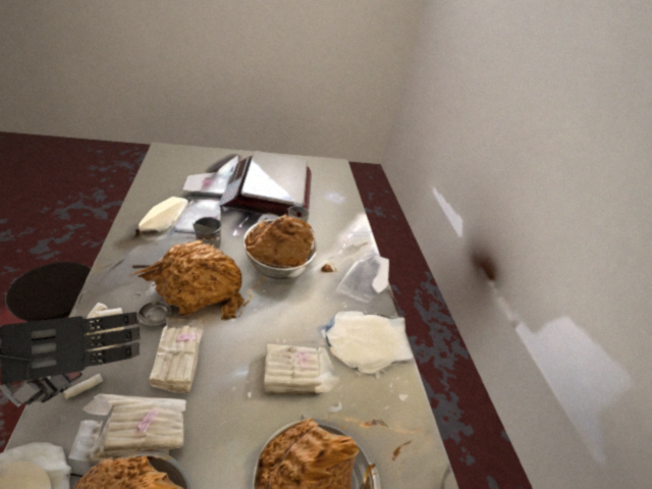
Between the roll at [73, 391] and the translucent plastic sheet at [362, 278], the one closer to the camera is the roll.
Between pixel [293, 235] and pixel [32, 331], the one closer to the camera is pixel [32, 331].
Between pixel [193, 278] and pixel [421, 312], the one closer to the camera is pixel [193, 278].
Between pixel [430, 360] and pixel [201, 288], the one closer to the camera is pixel [201, 288].
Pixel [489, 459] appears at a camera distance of 1.8 m.
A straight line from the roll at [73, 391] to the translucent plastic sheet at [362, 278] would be 0.9 m long.
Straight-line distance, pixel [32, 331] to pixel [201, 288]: 0.4 m.
